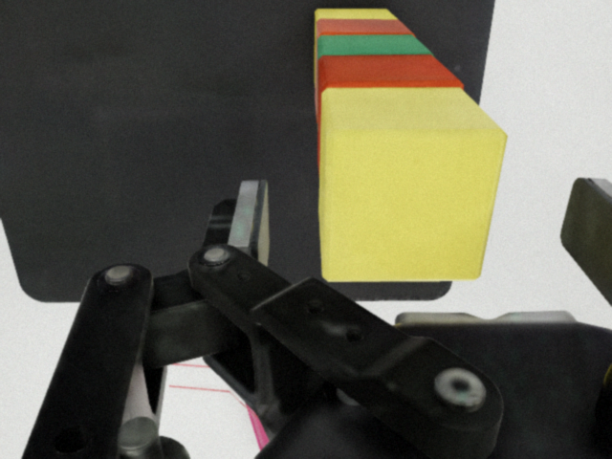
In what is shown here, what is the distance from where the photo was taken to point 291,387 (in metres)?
0.10

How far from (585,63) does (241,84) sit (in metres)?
0.24

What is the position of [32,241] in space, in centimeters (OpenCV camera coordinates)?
(-22.4, 1.0, 45.0)

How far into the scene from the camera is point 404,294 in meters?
0.48

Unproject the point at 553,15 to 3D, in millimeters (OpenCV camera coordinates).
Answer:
(168, -145, 372)

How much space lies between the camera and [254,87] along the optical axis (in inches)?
15.42

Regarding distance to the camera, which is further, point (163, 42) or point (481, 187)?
point (163, 42)

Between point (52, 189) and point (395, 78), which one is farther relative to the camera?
point (52, 189)

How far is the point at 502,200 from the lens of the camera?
0.44 metres

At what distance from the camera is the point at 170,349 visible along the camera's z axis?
0.11m

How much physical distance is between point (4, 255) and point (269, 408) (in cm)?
43.1

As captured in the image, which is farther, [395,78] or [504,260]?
[504,260]

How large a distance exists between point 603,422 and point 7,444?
2.088 ft

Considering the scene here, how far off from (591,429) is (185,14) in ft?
1.18

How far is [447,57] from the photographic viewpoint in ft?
1.26

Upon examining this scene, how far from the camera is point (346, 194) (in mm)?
156

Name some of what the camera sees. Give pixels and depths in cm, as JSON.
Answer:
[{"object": "yellow cube", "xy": [436, 184], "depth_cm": 15.5}]

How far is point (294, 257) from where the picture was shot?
460 millimetres
